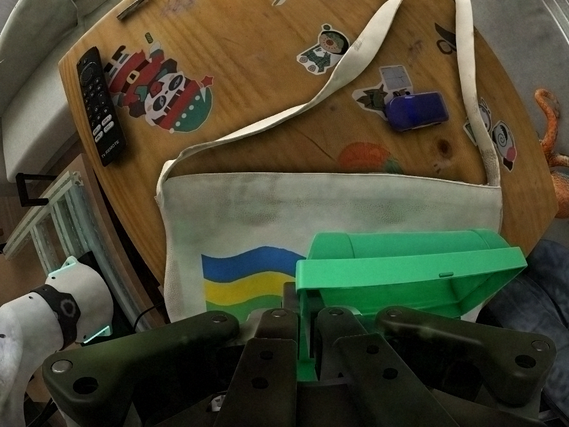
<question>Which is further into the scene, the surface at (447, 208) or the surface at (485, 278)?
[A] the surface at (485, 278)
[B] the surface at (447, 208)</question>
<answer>B</answer>
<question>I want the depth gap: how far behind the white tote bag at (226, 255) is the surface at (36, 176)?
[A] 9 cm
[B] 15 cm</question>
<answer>B</answer>
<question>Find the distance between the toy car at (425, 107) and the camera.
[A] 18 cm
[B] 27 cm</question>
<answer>A</answer>
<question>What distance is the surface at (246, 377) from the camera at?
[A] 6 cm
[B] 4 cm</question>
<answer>B</answer>
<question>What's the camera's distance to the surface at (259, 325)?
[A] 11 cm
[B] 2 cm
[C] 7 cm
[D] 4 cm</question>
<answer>C</answer>
